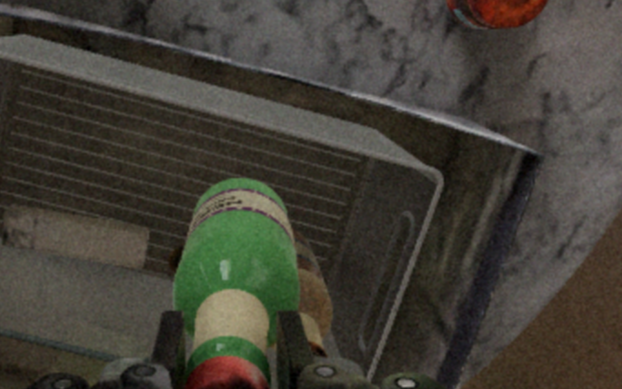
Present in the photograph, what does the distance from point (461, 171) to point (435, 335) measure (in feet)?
0.349

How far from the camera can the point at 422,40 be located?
463 mm

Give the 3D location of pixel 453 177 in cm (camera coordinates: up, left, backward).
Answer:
(1.1, -9.2, -47.4)

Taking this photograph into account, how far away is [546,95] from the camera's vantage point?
0.484m

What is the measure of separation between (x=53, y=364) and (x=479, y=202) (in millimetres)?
319

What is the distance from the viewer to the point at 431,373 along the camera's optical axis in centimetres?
43.3

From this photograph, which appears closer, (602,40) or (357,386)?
(357,386)

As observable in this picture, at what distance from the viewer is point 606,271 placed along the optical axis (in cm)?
137.6

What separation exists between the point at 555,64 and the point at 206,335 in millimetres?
355

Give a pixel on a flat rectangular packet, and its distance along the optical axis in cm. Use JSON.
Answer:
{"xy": [95, 244], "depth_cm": 44.9}

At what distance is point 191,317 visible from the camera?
0.245 meters

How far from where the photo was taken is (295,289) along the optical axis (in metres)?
0.258

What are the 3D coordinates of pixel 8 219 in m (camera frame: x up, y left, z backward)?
(-0.016, 0.200, -0.436)

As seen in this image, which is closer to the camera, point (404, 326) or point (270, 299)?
point (270, 299)

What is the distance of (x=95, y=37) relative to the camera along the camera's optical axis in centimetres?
43.2

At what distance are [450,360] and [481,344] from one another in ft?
0.411

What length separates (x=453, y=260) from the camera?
1.450ft

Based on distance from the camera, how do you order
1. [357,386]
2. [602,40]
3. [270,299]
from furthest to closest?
[602,40] > [270,299] > [357,386]
